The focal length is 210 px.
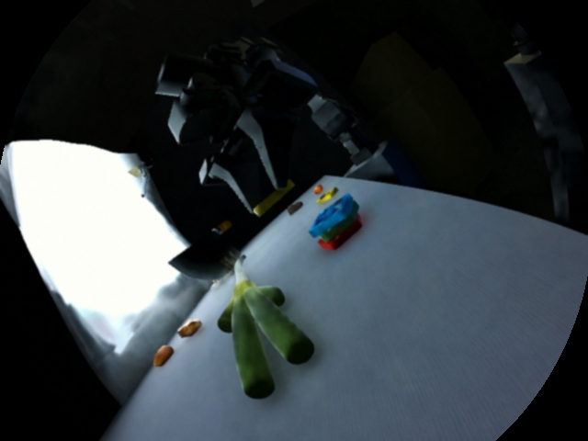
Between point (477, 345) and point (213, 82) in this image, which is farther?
point (213, 82)

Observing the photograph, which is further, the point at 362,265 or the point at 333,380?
the point at 362,265

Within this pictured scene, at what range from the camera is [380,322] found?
0.258 ft

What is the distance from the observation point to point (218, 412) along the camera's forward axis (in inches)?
3.35

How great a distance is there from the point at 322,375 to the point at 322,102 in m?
0.50

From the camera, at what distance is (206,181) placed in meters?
0.25

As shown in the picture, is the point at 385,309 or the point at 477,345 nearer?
the point at 477,345

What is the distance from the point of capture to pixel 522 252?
0.134 ft

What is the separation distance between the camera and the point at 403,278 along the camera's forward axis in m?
0.09

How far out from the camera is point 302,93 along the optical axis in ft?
0.59

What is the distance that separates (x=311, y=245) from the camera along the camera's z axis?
24.6 centimetres

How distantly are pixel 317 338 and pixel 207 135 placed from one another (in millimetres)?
225

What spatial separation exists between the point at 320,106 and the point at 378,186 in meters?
0.31

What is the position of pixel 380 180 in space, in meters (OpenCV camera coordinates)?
(0.199, -0.091, 0.437)

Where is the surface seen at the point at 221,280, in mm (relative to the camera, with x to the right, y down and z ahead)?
(-202, 169, 537)

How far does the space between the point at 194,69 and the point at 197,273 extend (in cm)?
42.0

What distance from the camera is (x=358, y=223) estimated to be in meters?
0.18
